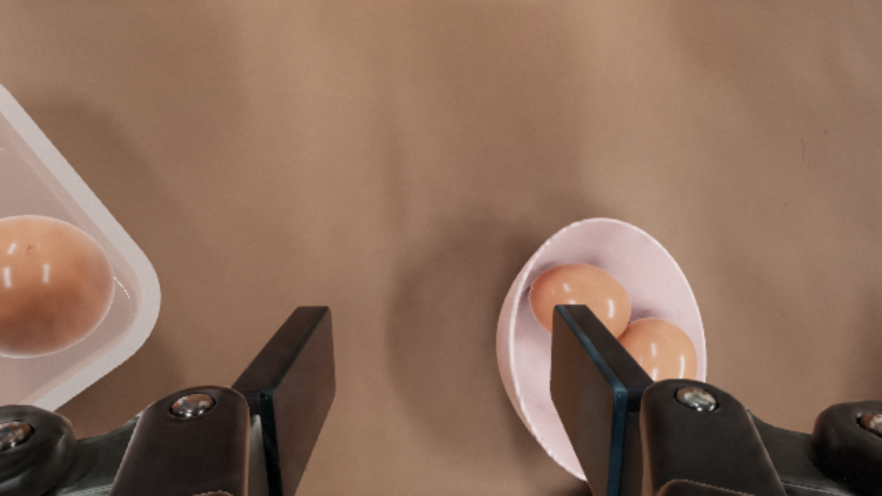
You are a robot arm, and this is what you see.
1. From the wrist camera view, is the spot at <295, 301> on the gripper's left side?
yep
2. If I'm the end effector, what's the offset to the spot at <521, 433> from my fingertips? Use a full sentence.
The displacement from the fingertips to the spot at <521, 433> in the end-effector frame is 4.0 cm to the right, 10.2 cm down and 11.7 cm forward.
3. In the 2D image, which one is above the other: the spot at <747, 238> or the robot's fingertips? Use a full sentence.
The spot at <747, 238> appears above the robot's fingertips in the 2D image.
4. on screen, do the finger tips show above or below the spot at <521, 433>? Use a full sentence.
In the 2D image, the finger tips are above the spot at <521, 433>.
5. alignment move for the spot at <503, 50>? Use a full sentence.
The gripper is lined up with the spot at <503, 50> once it moves 3.6 cm to the right and 9.1 cm up.
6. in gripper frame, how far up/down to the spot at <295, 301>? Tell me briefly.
It's 2.4 cm down.
